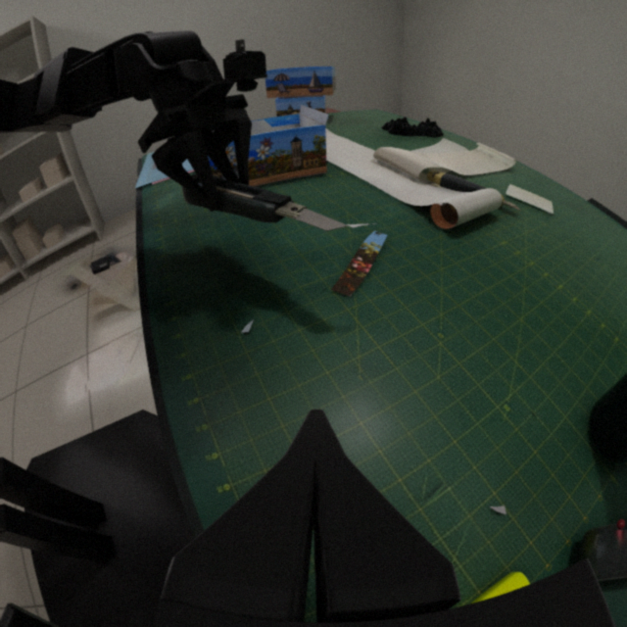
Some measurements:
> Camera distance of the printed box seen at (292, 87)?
Looks like 762 mm.
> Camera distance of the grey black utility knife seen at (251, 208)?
Looks like 254 mm.
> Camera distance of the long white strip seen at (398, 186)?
Looks like 474 mm.
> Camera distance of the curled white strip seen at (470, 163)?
Looks like 578 mm.
